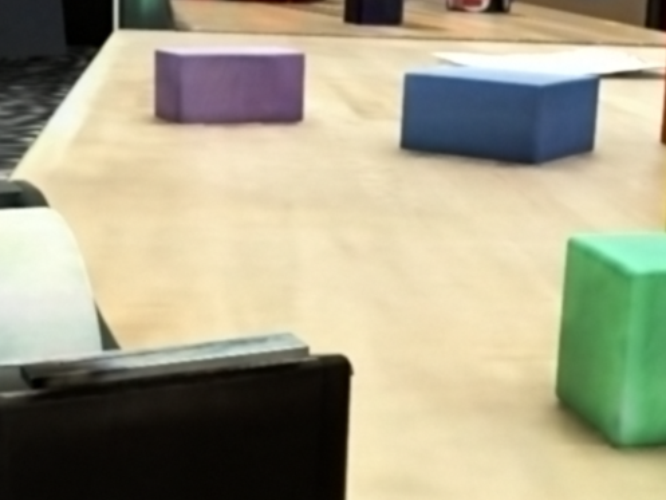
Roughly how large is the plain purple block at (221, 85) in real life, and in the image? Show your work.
True size: about 8.3 cm
Opposite edges: (154, 86), (304, 84)
Size in pixels = sqrt((304 - 154)^2 + (86 - 84)^2) = 150 px
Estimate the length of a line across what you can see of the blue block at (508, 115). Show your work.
True size: about 10.1 cm
Opposite edges: (402, 107), (596, 122)
Size in pixels = sqrt((596 - 402)^2 + (122 - 107)^2) = 195 px
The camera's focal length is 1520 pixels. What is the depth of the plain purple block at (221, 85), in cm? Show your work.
Distance = focal length * true size / size in pixels = 1520 * 8.3 / 150 = 84.1 cm
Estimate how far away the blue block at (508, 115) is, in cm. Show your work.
Distance = focal length * true size / size in pixels = 1520 * 10.1 / 195 = 78.7 cm
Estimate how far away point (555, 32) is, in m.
1.749
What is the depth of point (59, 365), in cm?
12.5
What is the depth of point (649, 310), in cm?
31.4
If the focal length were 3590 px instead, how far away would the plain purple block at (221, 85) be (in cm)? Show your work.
Distance = focal length * true size / size in pixels = 3590 * 8.3 / 150 = 198.6 cm
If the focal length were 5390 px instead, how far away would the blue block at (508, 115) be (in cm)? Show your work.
Distance = focal length * true size / size in pixels = 5390 * 10.1 / 195 = 279.2 cm
